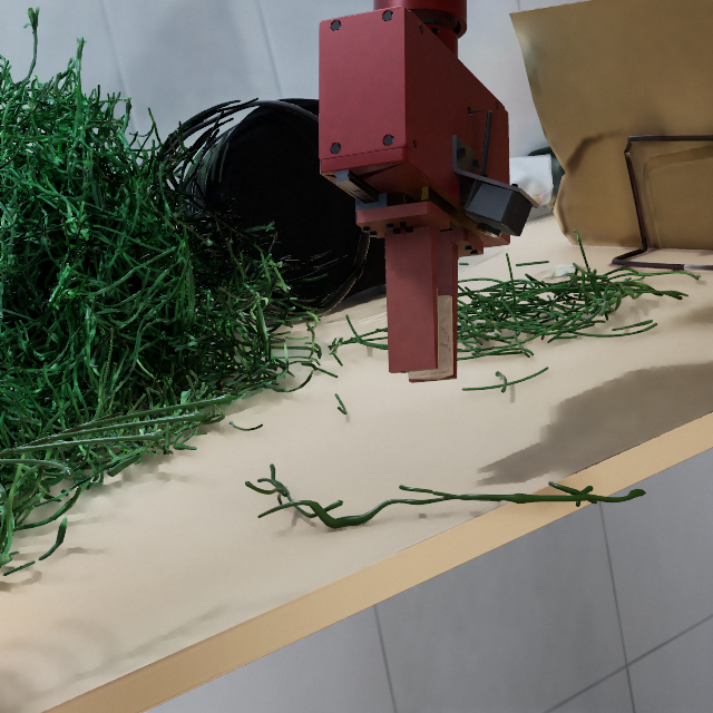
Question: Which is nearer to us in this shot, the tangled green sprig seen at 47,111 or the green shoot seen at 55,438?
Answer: The green shoot is in front.

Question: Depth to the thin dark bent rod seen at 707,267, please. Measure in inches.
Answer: Roughly 45 inches.

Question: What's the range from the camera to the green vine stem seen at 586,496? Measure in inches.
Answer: Roughly 28 inches from the viewpoint.

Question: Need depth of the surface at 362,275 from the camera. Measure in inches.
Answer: The surface at 362,275 sits about 50 inches away.

